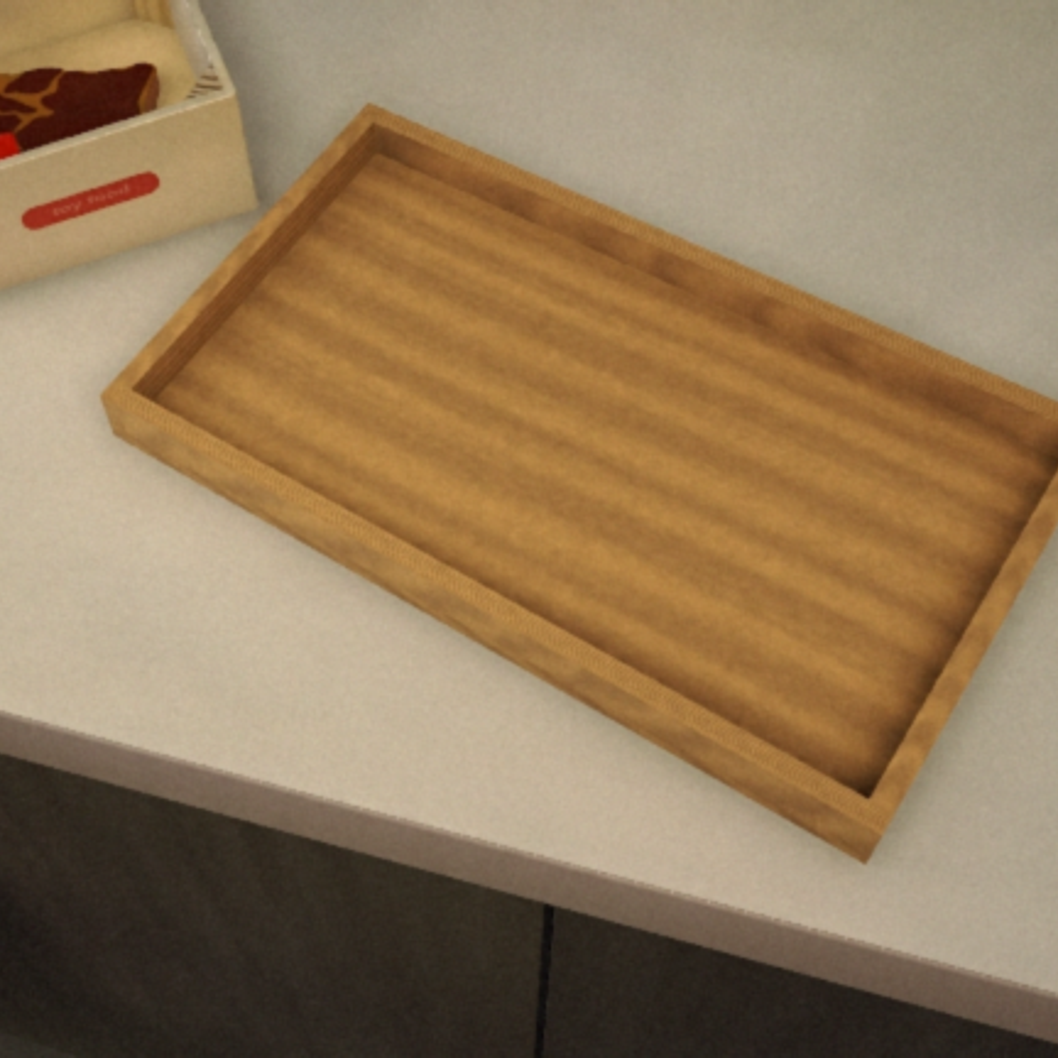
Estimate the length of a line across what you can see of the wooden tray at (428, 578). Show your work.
Real span ≈ 29.8 cm
Edges: (100, 394), (883, 834)
Apparent span = sqrt((883 - 100)^2 + (834 - 394)^2) = 898 px
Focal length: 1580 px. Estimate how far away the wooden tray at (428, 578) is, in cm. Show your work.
Depth = focal length * real span / apparent span = 1580 * 29.8 / 898 = 52.4 cm
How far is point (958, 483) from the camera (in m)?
0.54
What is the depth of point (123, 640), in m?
0.55
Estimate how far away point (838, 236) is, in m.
0.61
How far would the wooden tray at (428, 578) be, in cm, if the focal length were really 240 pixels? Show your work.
Depth = focal length * real span / apparent span = 240 * 29.8 / 898 = 8.0 cm
